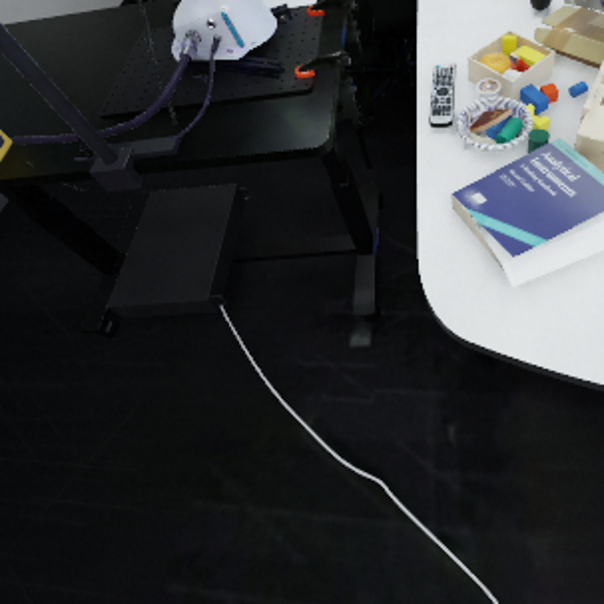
The remote control seen at [445, 80] appears at a camera distance of 0.96 m.
Looking through the camera, the blue book seen at [579, 188] is about 0.71 m away.
The depth of pixel [373, 567] is 1.31 m.
